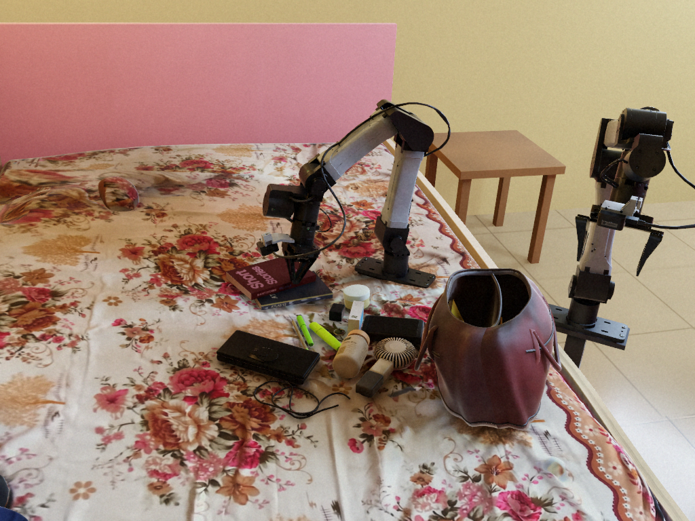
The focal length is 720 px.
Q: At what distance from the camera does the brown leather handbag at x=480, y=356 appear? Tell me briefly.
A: Maybe 1.21 meters.
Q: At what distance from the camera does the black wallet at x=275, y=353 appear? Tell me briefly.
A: Maybe 1.44 meters.
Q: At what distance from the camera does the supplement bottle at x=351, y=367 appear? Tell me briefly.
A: Maybe 1.42 meters.
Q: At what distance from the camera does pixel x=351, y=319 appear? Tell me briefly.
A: Maybe 1.54 meters.
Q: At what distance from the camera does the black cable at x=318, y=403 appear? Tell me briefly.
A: Maybe 1.35 meters.
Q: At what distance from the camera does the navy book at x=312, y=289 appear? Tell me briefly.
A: Maybe 1.72 meters.
